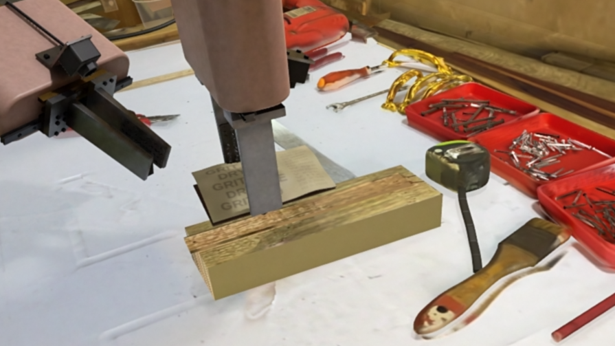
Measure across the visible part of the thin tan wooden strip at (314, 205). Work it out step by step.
True span ~ 20.7 cm
Edges: (187, 245), (404, 178)
Apparent span = sqrt((404 - 187)**2 + (245 - 178)**2) = 227 px
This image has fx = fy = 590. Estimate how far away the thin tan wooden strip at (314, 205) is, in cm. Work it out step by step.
Depth = focal length * true span / apparent span = 590 * 20.7 / 227 = 53.8 cm
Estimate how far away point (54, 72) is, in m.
0.49
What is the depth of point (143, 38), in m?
1.07
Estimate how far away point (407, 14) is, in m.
0.96
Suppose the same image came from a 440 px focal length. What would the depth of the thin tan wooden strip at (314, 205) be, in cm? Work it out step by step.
Depth = focal length * true span / apparent span = 440 * 20.7 / 227 = 40.1 cm
